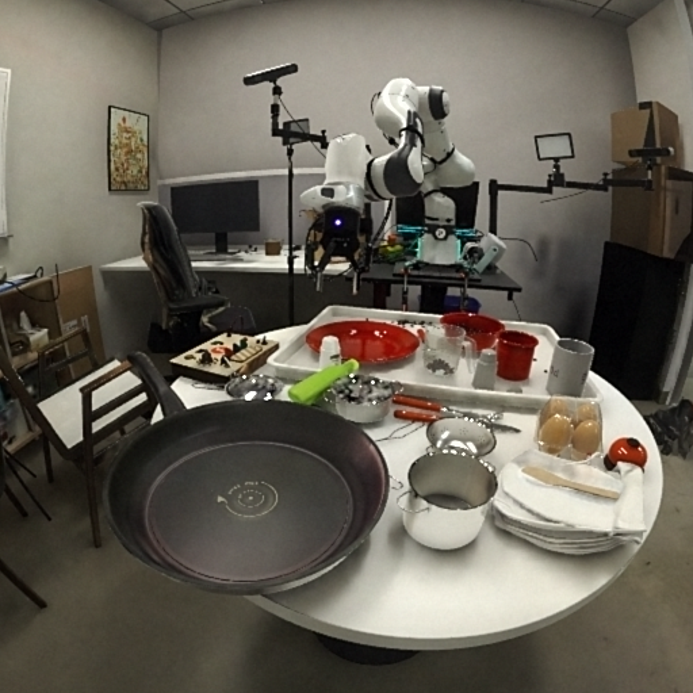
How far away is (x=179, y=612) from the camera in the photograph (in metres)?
0.843

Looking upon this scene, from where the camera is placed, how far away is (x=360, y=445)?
461 mm

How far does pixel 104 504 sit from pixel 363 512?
0.269 metres

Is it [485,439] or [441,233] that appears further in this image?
[441,233]

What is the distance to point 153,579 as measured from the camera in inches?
36.65

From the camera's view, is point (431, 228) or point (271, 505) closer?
point (271, 505)

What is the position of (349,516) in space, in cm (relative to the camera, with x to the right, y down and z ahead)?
(0.7, 18.9, 39.6)

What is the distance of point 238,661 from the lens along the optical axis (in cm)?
73.3

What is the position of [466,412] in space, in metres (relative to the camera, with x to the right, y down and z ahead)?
(0.200, 0.110, 0.608)

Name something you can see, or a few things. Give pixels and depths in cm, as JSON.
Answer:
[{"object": "metal cookware", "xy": [347, 387], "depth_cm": 60.8}, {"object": "metal container", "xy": [437, 498], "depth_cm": 42.7}, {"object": "dark frying pan", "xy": [324, 487], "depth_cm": 43.7}, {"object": "white folded cloth", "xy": [546, 516], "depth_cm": 35.3}]

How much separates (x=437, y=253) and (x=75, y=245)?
2.034m

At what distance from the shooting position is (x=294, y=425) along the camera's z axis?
526mm

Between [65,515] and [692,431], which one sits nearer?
[65,515]

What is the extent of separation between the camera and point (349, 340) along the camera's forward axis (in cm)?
90.7

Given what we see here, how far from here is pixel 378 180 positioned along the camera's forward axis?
2.453 feet

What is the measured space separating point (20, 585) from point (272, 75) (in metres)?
1.591

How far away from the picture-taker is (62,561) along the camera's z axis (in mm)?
888

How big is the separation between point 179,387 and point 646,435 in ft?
2.801
